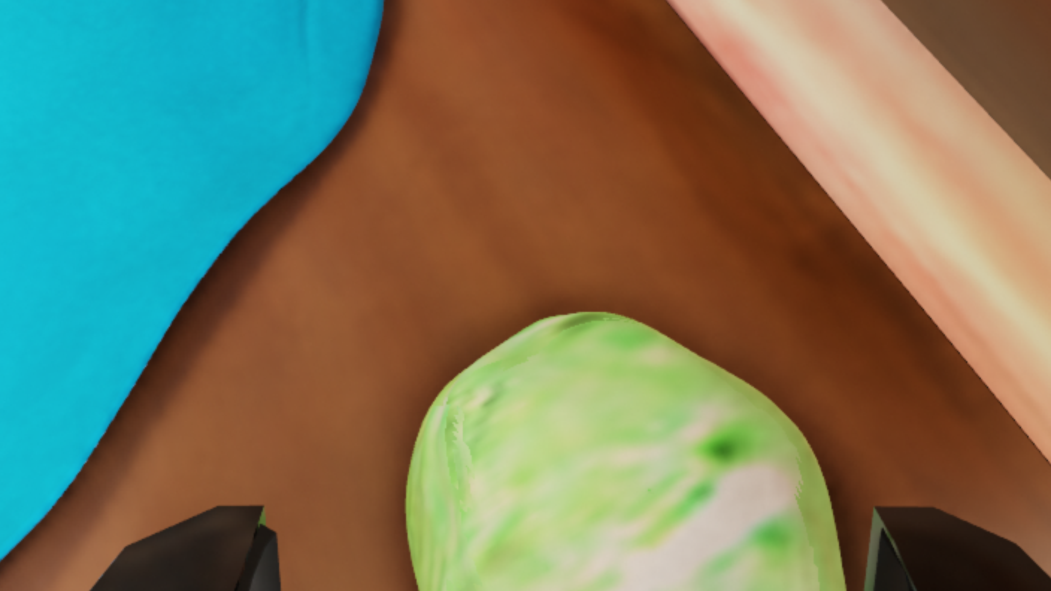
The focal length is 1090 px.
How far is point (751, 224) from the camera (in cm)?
18.9
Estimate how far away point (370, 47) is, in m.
0.204
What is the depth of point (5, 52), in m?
0.204
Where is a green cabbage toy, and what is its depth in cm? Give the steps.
Position in the image: (617, 452)
Opposite edges: (406, 525), (834, 525)
Size in the image = 834 - 406 = 428 px
Real size ~ 5.8 cm
Depth = focal length * real size / size in the image = 1090 * 5.8 / 428 = 14.8 cm
